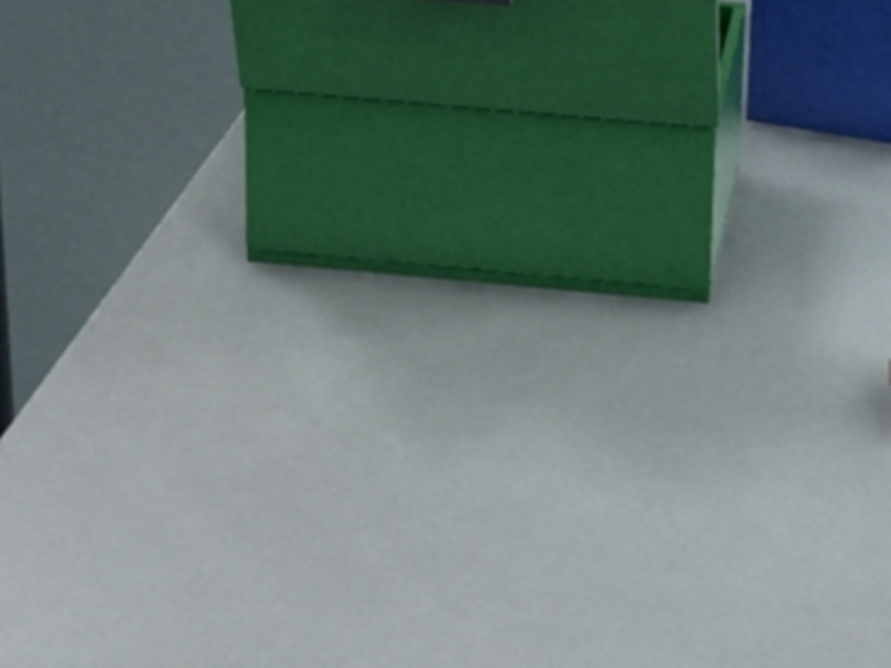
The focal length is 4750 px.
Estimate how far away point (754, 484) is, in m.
1.551
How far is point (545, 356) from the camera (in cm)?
162.3
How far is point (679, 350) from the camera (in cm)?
162.6
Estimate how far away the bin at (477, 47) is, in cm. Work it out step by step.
Real span: about 17.7 cm
Opposite edges: (238, 75), (742, 114)
Span in the image = sqrt((742 - 238)^2 + (114 - 75)^2) = 506 px
Depth = focal length * real span / span in the image = 4750 * 17.7 / 506 = 166.2 cm
